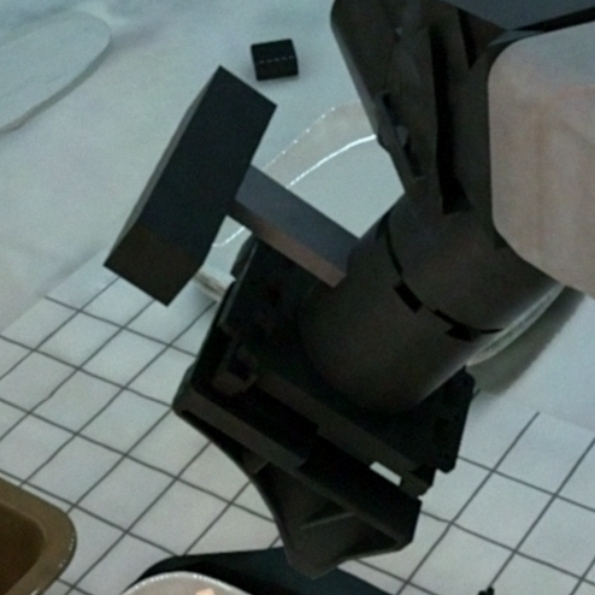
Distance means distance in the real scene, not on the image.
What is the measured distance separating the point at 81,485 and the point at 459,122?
510mm

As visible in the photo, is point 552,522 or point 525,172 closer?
point 525,172

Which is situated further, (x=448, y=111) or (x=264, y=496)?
(x=264, y=496)

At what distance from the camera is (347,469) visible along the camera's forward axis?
1.629 feet

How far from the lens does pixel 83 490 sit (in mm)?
816

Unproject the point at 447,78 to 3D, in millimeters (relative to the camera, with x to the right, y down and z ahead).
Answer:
(40, -57, 371)

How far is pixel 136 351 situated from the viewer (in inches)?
35.95

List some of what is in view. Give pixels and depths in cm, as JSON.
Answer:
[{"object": "translucent flat slab", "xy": [41, 64], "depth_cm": 120.5}, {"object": "small black block", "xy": [269, 52], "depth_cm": 117.3}]

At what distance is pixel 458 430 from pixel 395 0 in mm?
160

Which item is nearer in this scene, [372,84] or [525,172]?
[525,172]

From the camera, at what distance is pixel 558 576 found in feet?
2.41

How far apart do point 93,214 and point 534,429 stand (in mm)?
393

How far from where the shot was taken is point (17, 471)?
0.83m

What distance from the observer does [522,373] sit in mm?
865

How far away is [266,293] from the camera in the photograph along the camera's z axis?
49.8 centimetres

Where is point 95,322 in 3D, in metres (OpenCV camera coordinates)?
(-0.137, 0.017, 0.941)

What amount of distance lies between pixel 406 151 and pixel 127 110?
0.80 meters

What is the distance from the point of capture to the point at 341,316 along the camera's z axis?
46.9 cm
